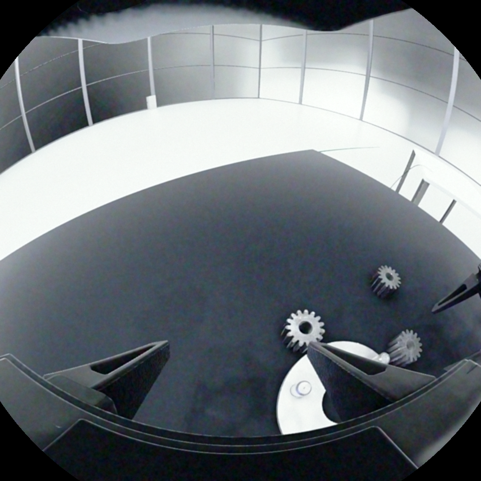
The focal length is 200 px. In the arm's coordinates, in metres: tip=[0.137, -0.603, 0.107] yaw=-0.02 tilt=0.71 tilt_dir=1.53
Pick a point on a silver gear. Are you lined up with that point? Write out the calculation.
Silver gear: at (304, 322)
Where the gripper would land, going straight down: (237, 379)
Offset right in the image ≈ 0.070 m
Offset up in the image ≈ 0.052 m
Image right, in the arm's axes = (cos(yaw), sin(yaw)) = (cos(-0.02), sin(-0.02)) = (1.000, -0.020)
Image up, in the arm's axes = (-sin(yaw), cos(yaw)) = (0.020, 1.000)
Move = offset right × image right + offset up × image up = 0.070 × (1.000, -0.020) + 0.052 × (0.020, 1.000) = (0.071, 0.051) m
New position = tip + move = (0.137, -0.603) + (0.071, 0.051) = (0.208, -0.552) m
Length of the move = √(0.071² + 0.051²) = 0.087 m
Lined up (within 0.02 m)? 0.087 ≥ 0.02, so no
